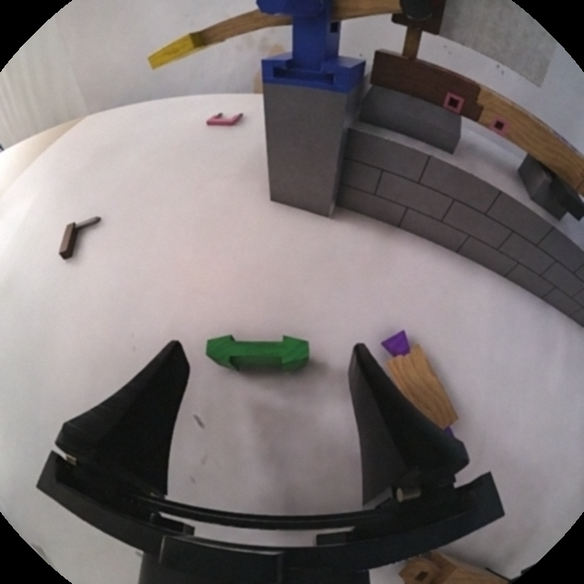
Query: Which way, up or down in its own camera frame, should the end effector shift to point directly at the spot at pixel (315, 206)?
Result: Up
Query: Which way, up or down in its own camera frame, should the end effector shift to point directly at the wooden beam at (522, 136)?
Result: Up
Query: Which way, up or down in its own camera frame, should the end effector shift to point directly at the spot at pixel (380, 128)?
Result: Up
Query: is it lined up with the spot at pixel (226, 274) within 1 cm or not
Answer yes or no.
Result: No
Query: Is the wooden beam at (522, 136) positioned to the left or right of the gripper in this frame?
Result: Right
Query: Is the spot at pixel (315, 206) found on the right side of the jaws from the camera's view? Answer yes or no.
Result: Yes
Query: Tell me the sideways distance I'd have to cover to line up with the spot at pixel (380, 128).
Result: 7.5 cm right
